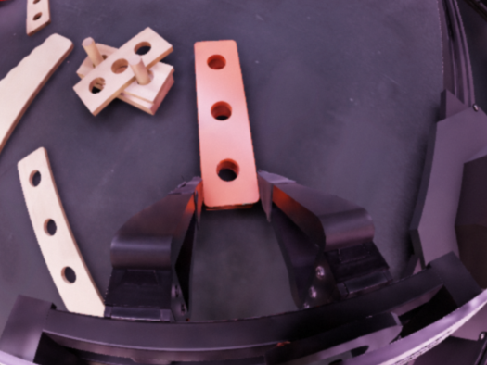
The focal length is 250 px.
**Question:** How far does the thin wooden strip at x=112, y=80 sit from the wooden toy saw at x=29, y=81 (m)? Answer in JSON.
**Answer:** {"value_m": 0.095}

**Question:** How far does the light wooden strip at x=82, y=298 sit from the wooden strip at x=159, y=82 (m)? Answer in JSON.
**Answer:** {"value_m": 0.150}

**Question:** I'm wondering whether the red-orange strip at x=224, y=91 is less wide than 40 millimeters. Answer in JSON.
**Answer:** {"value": true}

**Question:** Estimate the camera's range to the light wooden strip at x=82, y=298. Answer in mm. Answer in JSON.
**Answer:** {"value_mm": 124}

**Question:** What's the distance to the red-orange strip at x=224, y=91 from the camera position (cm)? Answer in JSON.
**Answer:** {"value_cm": 15.3}

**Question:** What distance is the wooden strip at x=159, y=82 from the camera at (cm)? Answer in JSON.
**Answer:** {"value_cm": 15.5}

